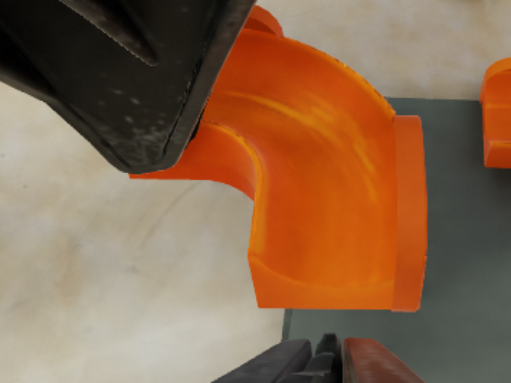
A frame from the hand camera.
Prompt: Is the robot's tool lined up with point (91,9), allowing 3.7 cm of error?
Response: No

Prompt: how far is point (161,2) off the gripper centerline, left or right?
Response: I'd say 2.9 cm left.

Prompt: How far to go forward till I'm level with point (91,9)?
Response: Looks like 3.6 cm.

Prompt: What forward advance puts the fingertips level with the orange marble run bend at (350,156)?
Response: It's 6.3 cm.

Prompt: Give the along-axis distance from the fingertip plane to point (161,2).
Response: Around 4.3 cm forward.

